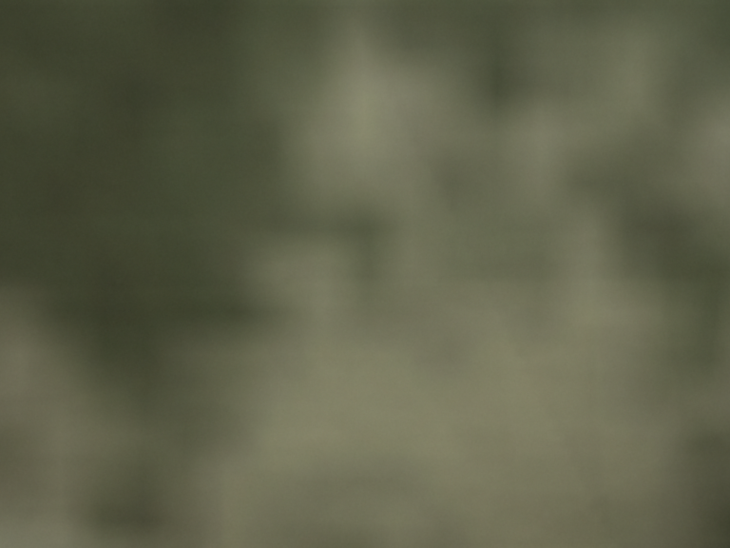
Give the depth of the spot at pixel (252, 132) relative to the camera.
3.0 inches
How far is the spot at pixel (344, 373) from where the picture was taken?
3.1 inches
Length of the straight line joining the spot at pixel (566, 183) and the spot at pixel (24, 12)?
1.6 inches
how far between the spot at pixel (405, 191) and the spot at pixel (190, 506)
1.1 inches
Say the depth of the spot at pixel (405, 191).
3.0 inches
